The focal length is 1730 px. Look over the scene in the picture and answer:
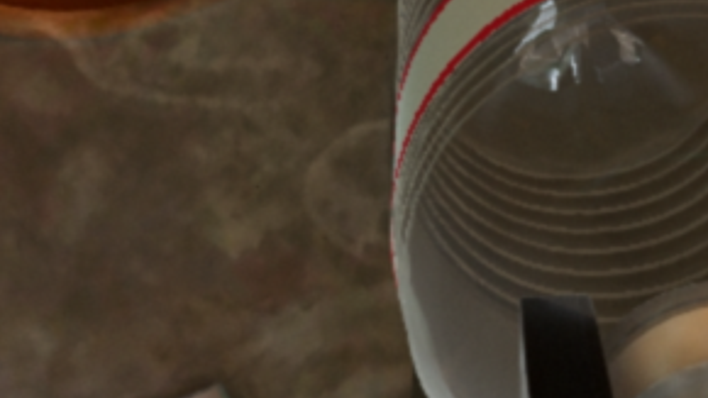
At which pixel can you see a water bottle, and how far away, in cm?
(601, 157), 16.9 cm

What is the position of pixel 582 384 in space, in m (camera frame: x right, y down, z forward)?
(0.020, 0.016, 0.148)

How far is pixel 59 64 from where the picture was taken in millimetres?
529

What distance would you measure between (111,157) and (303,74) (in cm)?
6.6

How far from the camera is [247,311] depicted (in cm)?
55.6

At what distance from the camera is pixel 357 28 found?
0.525 m

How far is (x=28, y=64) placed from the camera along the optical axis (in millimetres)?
529

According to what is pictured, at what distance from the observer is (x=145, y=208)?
54.5 centimetres

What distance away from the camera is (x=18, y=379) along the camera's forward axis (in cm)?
56.5

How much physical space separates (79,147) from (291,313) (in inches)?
3.35

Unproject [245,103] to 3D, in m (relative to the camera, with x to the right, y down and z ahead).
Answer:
(-0.033, -0.029, 0.533)

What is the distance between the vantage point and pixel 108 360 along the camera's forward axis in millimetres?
562

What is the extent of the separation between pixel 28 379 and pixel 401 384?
0.399 feet

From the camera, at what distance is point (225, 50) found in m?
0.527
